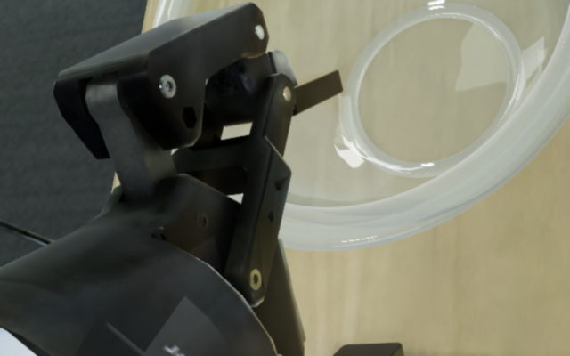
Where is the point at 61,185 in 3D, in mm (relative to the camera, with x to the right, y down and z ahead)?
(-352, 12, 1502)

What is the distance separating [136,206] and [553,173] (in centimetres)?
19.5

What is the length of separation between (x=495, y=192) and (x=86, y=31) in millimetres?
1325

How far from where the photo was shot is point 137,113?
20.8cm

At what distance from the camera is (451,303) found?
0.357 metres

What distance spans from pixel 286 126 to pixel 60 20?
1.463 meters

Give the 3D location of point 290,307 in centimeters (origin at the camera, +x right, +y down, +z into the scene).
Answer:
(0.2, 3.4, 24.9)

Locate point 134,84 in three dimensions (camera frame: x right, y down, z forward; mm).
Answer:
(-32, -20, 205)

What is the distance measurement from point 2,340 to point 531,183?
25.5 cm

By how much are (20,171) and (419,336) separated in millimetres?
1296

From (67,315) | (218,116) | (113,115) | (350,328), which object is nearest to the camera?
(67,315)

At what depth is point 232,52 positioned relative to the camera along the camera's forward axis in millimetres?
234

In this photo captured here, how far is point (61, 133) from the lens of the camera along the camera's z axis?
1.543 metres

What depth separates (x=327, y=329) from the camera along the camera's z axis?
379 mm

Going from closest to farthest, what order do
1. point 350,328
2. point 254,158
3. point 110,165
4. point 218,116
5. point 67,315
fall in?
point 67,315 < point 254,158 < point 218,116 < point 350,328 < point 110,165

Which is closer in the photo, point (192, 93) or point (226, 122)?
point (192, 93)

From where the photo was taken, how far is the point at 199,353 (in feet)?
0.566

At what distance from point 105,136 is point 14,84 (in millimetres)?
1498

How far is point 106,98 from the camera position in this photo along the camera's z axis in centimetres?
20.9

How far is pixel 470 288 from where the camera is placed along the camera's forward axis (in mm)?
356

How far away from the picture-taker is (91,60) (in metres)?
0.222

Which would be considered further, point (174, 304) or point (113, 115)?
point (113, 115)

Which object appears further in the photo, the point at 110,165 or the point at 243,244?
the point at 110,165
